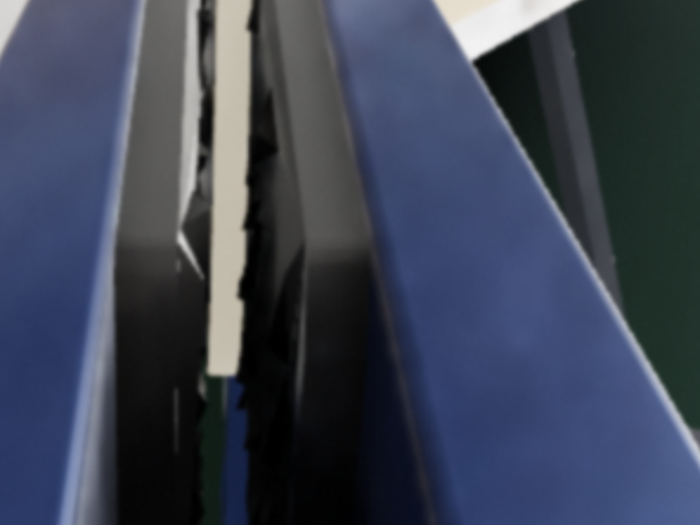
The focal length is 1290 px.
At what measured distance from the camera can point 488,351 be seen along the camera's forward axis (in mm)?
34

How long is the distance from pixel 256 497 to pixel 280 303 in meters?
0.018

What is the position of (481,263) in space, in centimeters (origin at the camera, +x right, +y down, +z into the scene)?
(0.4, 0.0, 3.8)

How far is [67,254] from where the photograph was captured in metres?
0.037

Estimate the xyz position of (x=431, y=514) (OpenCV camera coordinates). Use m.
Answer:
(0.002, 0.006, 0.029)

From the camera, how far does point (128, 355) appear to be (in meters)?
0.040

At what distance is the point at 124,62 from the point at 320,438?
0.057 ft

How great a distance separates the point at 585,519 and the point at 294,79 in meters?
0.027

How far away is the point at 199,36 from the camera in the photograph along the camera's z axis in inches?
2.36

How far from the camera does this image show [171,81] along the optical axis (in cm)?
5.0

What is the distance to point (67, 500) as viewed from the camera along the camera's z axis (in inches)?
1.09

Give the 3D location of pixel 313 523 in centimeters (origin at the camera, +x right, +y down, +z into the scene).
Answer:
(-0.1, 0.9, 4.4)

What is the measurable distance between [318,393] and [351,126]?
1.1 centimetres

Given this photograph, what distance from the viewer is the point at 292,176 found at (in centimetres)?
4.5

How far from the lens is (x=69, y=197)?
0.130 ft

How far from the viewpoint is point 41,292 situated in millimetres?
35
